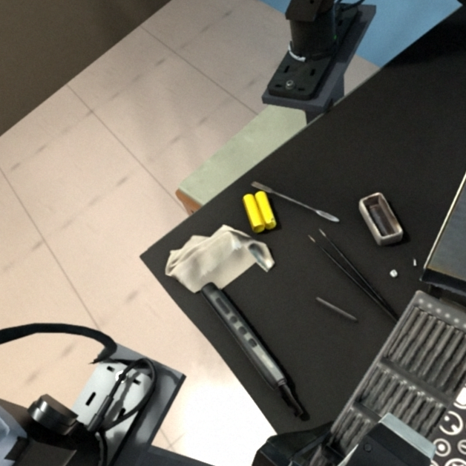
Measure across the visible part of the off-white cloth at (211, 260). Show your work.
Actual span ≈ 11.1 cm
Opposite edges: (172, 276), (261, 241)
Span in the image = √((261 - 172)² + (276 - 241)²) = 96 px
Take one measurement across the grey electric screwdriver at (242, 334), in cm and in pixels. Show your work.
Actual span ≈ 17.2 cm
Opposite edges: (205, 284), (301, 414)
Span in the image = √((301 - 205)² + (414 - 284)²) = 162 px
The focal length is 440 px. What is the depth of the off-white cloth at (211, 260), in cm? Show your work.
Distance from the camera = focal length × actual span / span in the image = 440 × 11.1 / 96 = 50.9 cm
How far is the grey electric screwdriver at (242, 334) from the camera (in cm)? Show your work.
Distance from the camera = focal length × actual span / span in the image = 440 × 17.2 / 162 = 46.7 cm
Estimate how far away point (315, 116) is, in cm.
73.3
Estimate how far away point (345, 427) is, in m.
0.325
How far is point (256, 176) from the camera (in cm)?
57.3
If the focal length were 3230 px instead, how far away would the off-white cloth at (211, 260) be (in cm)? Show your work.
Distance from the camera = focal length × actual span / span in the image = 3230 × 11.1 / 96 = 373.5 cm
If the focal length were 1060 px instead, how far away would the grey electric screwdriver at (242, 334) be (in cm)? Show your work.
Distance from the camera = focal length × actual span / span in the image = 1060 × 17.2 / 162 = 112.5 cm
